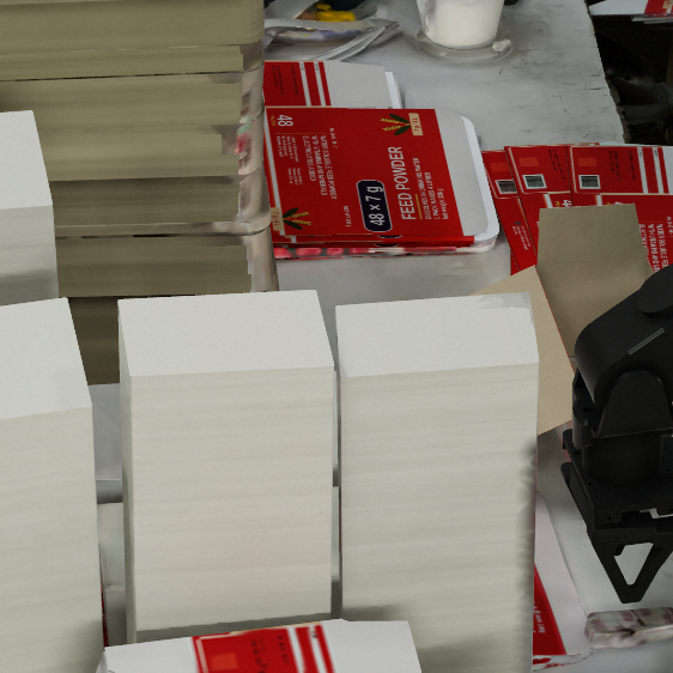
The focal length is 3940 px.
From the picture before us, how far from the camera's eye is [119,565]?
2.82 meters

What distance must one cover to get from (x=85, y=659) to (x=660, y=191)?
0.91 m

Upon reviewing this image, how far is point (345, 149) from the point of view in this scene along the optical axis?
3.47 m

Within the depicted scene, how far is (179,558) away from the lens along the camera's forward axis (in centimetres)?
263.8

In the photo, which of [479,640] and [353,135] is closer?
[479,640]

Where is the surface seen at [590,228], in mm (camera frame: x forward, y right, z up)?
(3144, 203, 87)

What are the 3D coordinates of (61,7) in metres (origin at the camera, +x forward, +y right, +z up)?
(2.951, -0.206, 0.247)

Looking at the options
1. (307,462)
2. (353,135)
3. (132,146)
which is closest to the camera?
(307,462)

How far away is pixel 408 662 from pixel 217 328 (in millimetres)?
255

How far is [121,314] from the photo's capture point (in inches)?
103.33

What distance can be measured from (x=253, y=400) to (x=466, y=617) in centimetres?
25.0

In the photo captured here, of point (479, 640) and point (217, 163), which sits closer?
point (479, 640)

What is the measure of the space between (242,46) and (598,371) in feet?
1.40

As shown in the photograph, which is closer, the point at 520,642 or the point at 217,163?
the point at 520,642

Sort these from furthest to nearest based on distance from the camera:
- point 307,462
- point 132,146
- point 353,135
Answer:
point 353,135 → point 132,146 → point 307,462

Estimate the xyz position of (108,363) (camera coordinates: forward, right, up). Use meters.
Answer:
(3.115, -0.180, -0.021)

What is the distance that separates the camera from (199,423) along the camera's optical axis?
8.475 feet

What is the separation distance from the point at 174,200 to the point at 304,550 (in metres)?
0.48

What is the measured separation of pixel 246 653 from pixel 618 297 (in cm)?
67.5

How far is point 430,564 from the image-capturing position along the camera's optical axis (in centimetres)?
269.0

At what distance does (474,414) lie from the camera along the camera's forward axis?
263.9 cm

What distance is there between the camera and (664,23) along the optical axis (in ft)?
12.38

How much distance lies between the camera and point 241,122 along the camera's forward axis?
3013mm
